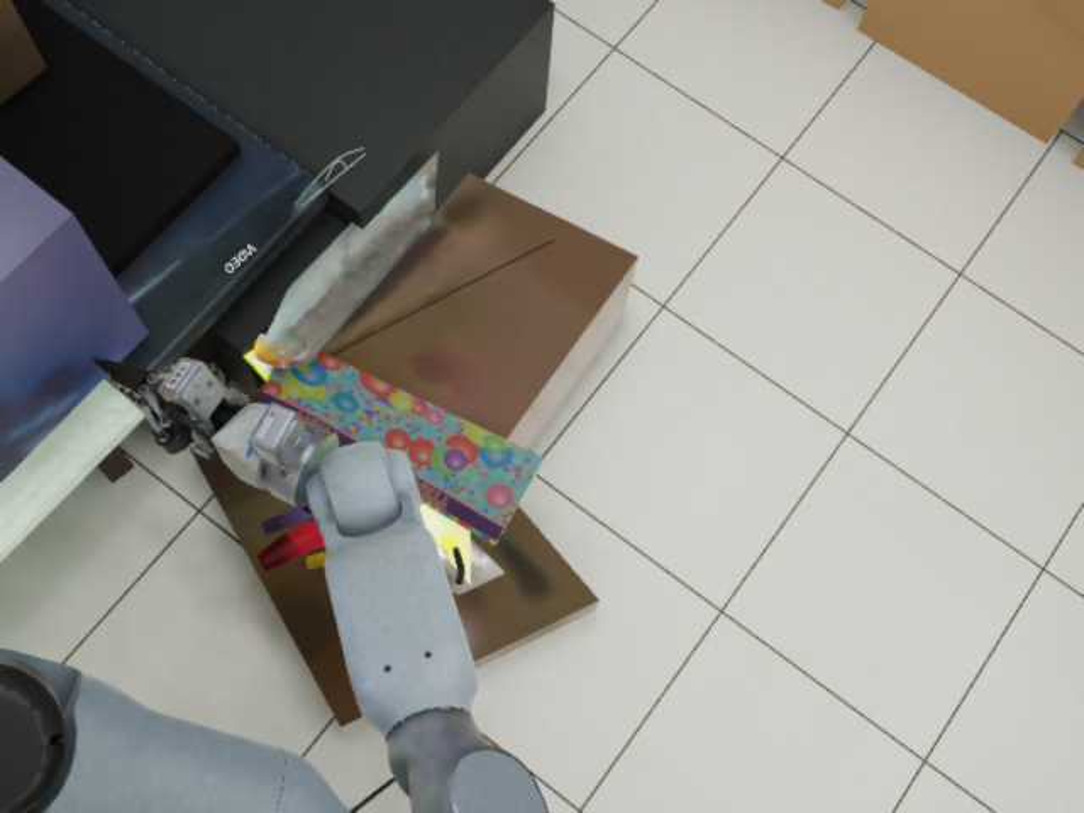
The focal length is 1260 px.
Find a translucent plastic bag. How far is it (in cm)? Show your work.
Position in the image: (293, 327)
Edges: (266, 363), (436, 168)
Apparent size = sqrt((436 - 266)^2 + (363 - 168)^2) = 259 px
True size: about 32.6 cm
Depth = focal length * true size / apparent size = 1260 * 32.6 / 259 = 158.6 cm
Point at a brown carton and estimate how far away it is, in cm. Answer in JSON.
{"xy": [461, 314], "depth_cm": 150.6}
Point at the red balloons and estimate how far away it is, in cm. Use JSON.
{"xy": [276, 558], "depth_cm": 145.3}
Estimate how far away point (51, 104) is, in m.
1.47
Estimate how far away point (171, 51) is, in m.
1.55
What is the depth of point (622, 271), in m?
1.54
